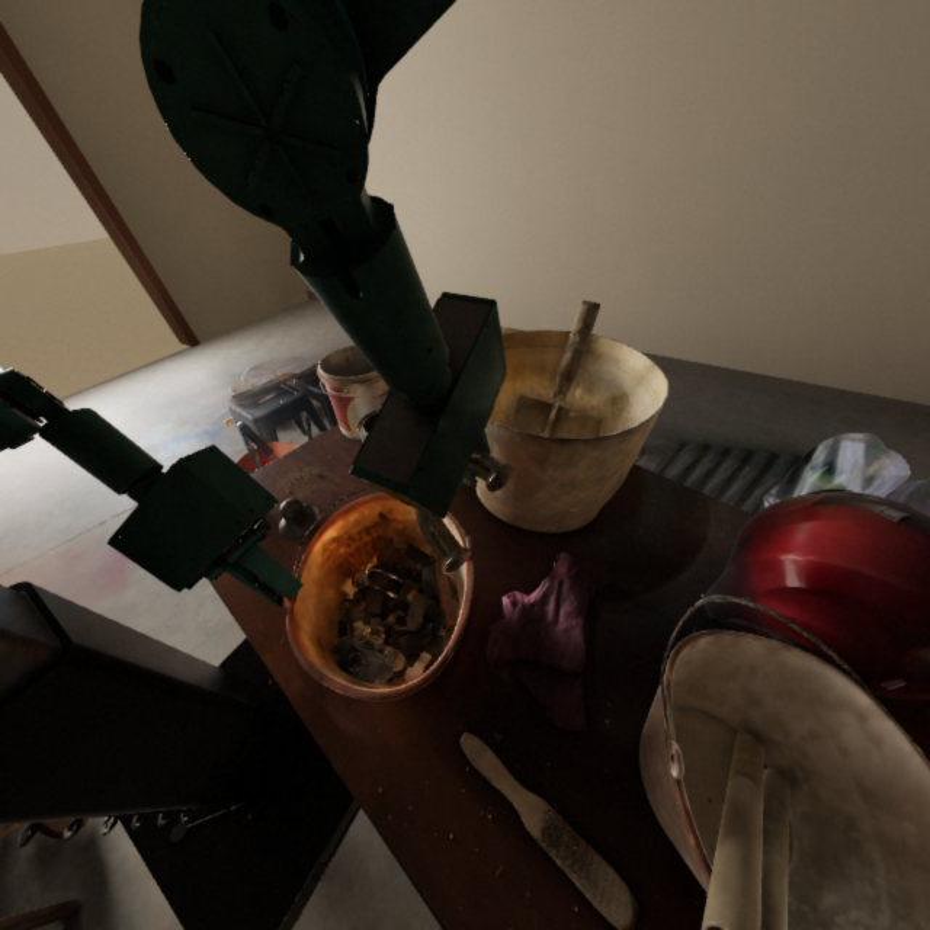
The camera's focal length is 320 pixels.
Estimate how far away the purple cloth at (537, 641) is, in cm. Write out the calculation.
Actual size ≈ 14.8 cm
Opposite edges: (484, 641), (584, 642)
Apparent size = sqrt((584 - 484)^2 + (642 - 641)^2) = 100 px
Distance = focal length * actual size / apparent size = 320 * 14.8 / 100 = 47.4 cm
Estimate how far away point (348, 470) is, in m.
0.778
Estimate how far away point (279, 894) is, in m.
0.556
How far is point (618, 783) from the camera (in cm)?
38.9
